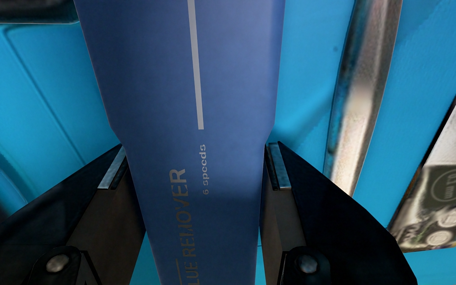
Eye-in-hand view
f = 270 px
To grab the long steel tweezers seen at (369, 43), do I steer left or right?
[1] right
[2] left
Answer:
[1] right
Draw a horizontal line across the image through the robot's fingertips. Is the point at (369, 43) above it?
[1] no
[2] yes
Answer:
[2] yes
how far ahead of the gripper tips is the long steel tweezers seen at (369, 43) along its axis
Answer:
1.5 centimeters
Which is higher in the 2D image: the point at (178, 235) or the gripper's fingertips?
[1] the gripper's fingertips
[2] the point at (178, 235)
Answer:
[1] the gripper's fingertips
